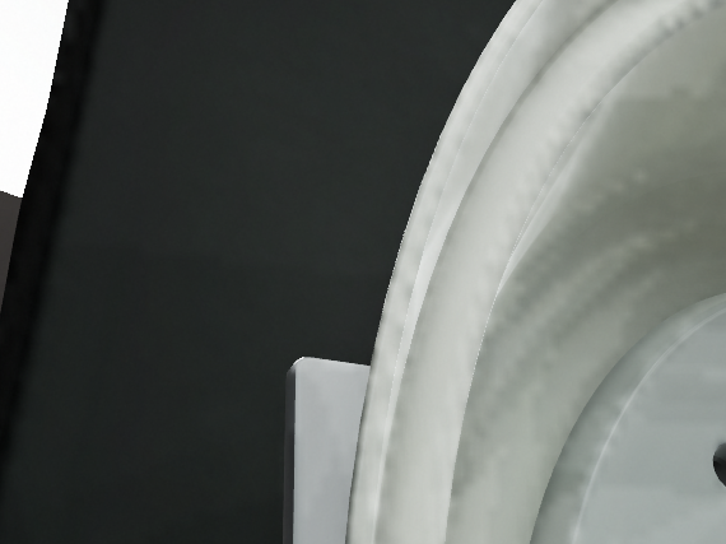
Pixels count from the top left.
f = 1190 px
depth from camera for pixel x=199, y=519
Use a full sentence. From where the picture was taken, pixel x=199, y=519 is about 147 mm away.
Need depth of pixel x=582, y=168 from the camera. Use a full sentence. The image puts pixel x=582, y=168 at a depth of 138 mm.
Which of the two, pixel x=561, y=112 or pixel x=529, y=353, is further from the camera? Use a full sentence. Comparing pixel x=561, y=112 with pixel x=529, y=353, the object at greater depth is pixel x=529, y=353.
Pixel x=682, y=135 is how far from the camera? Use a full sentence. Relative to the camera, pixel x=682, y=135 sits at a depth of 157 mm.
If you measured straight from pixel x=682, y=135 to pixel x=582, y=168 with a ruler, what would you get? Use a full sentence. The segment joining pixel x=682, y=135 and pixel x=582, y=168 has a length of 26 mm.
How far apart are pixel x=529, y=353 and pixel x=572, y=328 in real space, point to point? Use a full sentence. distance from pixel x=529, y=353 to pixel x=572, y=328 is roughly 9 mm
